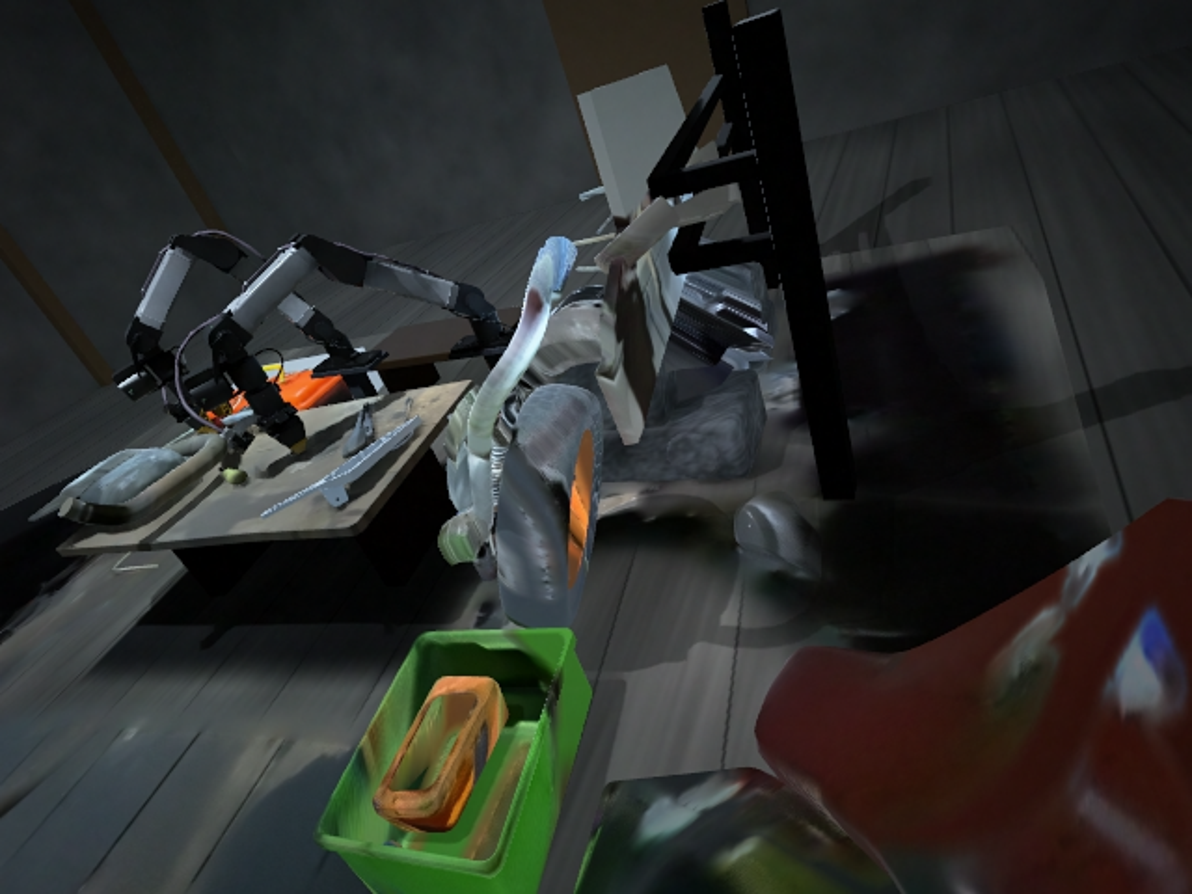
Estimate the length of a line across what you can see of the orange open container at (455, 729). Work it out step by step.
Actual size ≈ 11.3 cm
Edges: (406, 734), (482, 772)
Apparent size = √((482 − 406)² + (772 − 734)²) = 85 px
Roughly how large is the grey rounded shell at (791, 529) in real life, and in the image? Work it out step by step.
Actual size ≈ 15.8 cm
Edges: (735, 508), (823, 541)
Apparent size = √((823 − 735)² + (541 − 508)²) = 94 px
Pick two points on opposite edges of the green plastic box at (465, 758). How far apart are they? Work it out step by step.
Actual size ≈ 26.8 cm
Edges: (366, 731), (566, 786)
Apparent size = √((566 − 366)² + (786 − 731)²) = 207 px
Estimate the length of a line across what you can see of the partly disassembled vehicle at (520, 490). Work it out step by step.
Actual size ≈ 48.2 cm
Edges: (513, 621), (534, 262)
Apparent size = √((534 − 513)² + (621 − 262)²) = 360 px
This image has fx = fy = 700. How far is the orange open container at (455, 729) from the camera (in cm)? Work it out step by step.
Distance = focal length × actual size ÷ apparent size = 700 × 11.3 ÷ 85 = 93.1 cm
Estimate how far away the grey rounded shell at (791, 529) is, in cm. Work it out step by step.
Distance = focal length × actual size ÷ apparent size = 700 × 15.8 ÷ 94 = 117.7 cm
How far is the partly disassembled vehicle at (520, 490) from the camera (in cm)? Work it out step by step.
Distance = focal length × actual size ÷ apparent size = 700 × 48.2 ÷ 360 = 93.7 cm
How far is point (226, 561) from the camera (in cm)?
152.4
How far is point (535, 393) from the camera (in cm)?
99.9
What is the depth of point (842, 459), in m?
1.091
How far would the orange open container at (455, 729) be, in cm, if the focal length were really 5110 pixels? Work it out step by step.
Distance = focal length × actual size ÷ apparent size = 5110 × 11.3 ÷ 85 = 679.3 cm
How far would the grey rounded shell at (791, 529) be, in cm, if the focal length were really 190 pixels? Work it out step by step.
Distance = focal length × actual size ÷ apparent size = 190 × 15.8 ÷ 94 = 31.9 cm
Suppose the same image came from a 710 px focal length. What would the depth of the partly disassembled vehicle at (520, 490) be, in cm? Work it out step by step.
Distance = focal length × actual size ÷ apparent size = 710 × 48.2 ÷ 360 = 95.1 cm
